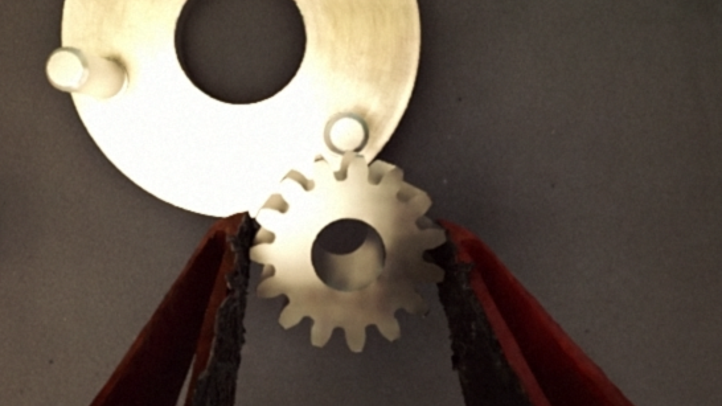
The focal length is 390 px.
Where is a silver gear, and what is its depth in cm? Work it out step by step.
Location: (381, 290)
Endpoints: (281, 326), (409, 184)
Size in the image = sqrt((409 - 281)**2 + (326 - 184)**2) = 191 px
Real size ~ 4.3 cm
Depth = focal length * real size / size in the image = 390 * 4.3 / 191 = 8.8 cm
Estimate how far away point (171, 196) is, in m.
0.153
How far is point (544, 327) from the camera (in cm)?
6.4
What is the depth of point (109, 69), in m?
0.140
